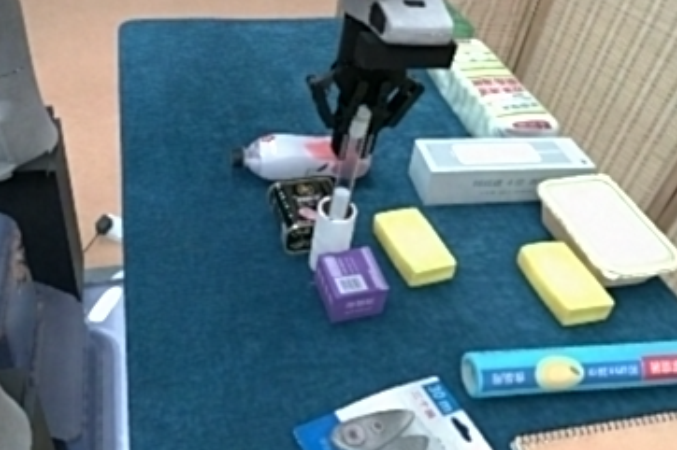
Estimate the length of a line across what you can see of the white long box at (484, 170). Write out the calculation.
Real size ~ 27.9 cm
Edge pixels: (407, 173), (596, 166)
Size in pixels = sqrt((596 - 407)**2 + (173 - 166)**2) = 189 px
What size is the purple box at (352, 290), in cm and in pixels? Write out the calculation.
Real size ~ 8.1 cm
Edge pixels: (344, 250), (358, 317)
Size in pixels = sqrt((358 - 344)**2 + (317 - 250)**2) = 68 px
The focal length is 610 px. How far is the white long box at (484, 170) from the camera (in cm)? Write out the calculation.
Distance = focal length * real size / size in pixels = 610 * 27.9 / 189 = 90.0 cm
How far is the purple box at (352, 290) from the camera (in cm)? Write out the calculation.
Distance = focal length * real size / size in pixels = 610 * 8.1 / 68 = 72.7 cm
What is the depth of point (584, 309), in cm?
73.8
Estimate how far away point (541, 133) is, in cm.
99.3
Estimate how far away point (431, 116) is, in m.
1.114
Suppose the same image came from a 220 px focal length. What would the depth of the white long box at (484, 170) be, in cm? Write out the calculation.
Distance = focal length * real size / size in pixels = 220 * 27.9 / 189 = 32.5 cm
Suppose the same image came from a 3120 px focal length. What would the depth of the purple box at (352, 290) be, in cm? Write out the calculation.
Distance = focal length * real size / size in pixels = 3120 * 8.1 / 68 = 371.6 cm
